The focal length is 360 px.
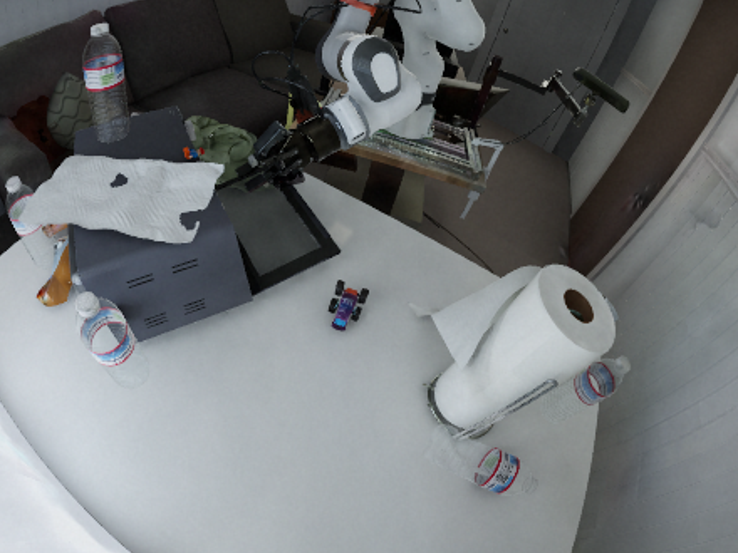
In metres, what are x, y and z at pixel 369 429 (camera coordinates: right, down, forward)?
(0.003, 0.228, 0.506)

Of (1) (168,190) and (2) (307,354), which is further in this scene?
(2) (307,354)

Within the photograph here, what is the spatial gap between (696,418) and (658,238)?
906 millimetres

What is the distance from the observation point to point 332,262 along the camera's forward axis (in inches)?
26.98

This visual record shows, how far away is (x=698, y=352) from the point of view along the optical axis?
0.791 meters

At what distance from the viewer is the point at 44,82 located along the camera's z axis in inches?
37.20

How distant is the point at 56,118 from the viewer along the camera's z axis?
3.094 feet

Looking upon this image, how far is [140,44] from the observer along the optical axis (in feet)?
4.324

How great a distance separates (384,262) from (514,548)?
0.577 meters

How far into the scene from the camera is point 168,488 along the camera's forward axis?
0.372 meters

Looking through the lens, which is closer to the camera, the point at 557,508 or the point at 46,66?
the point at 557,508

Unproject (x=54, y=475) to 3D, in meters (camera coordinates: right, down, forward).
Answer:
(-0.430, 0.287, 0.314)

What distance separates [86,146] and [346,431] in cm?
61.1

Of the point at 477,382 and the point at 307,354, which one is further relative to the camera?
the point at 307,354

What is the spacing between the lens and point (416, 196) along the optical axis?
5.598 ft

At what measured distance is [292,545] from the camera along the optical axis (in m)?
0.375

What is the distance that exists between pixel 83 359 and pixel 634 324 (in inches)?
68.72
